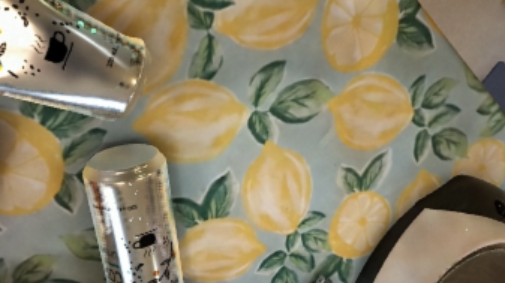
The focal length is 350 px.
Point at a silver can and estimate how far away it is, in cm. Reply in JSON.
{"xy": [122, 183], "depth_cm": 21.8}
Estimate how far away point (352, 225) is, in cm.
35.6
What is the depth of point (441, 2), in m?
1.181
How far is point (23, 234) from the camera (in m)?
0.270
